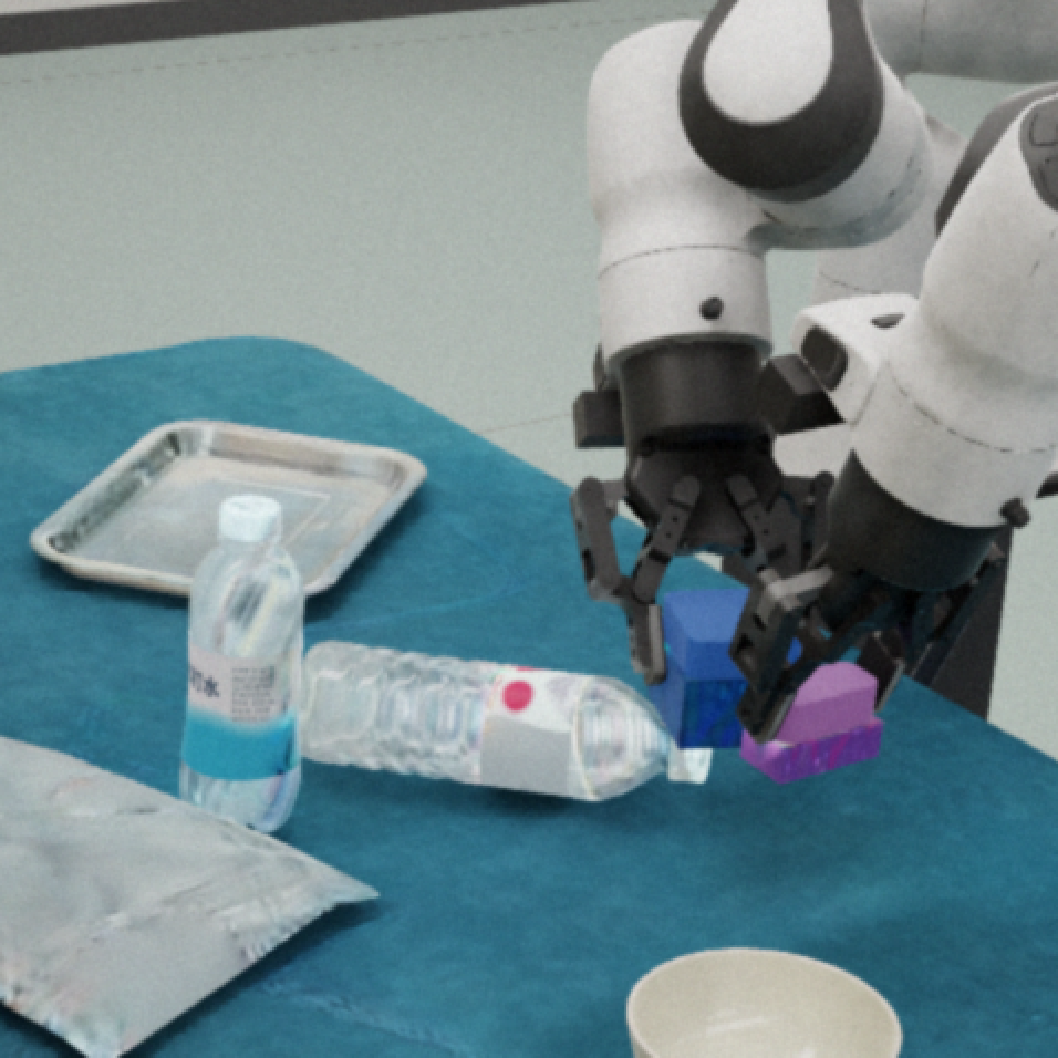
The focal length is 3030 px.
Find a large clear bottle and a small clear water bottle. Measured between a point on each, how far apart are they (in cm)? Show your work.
Large clear bottle: pixel (536, 740), depth ~ 155.6 cm
Small clear water bottle: pixel (237, 660), depth ~ 148.3 cm
Offset in the image plane ~ 15.2 cm
Depth offset = 155.6 - 148.3 = 7.3 cm
Distance = sqrt(offset in the image plane**2 + depth offset**2) = sqrt(15.2**2 + 7.3**2) = 16.9 cm
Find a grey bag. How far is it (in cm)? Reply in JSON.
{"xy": [3, 901], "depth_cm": 139.6}
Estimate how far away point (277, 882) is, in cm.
143.6
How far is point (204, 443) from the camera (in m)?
2.005
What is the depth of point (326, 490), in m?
1.962
